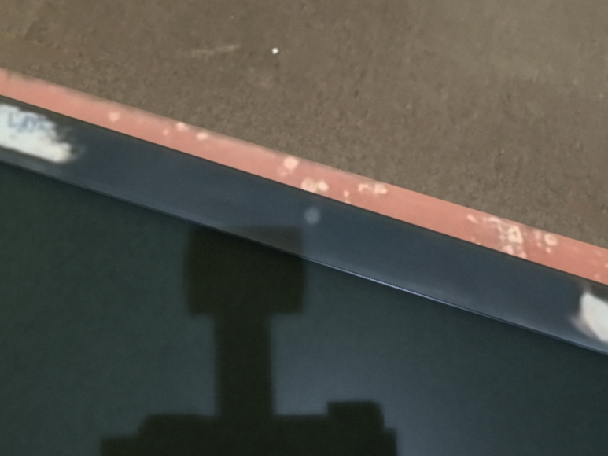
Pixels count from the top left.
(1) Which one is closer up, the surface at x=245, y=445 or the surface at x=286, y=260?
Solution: surface at x=245, y=445
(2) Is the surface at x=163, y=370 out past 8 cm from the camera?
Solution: Yes
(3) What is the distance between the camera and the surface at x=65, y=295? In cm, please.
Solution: 15.9
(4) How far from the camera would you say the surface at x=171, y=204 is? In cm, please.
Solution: 16.7
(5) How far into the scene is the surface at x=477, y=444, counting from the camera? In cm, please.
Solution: 14.6
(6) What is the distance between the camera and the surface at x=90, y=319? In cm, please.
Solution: 15.6
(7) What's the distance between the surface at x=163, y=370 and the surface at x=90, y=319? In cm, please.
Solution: 3.5
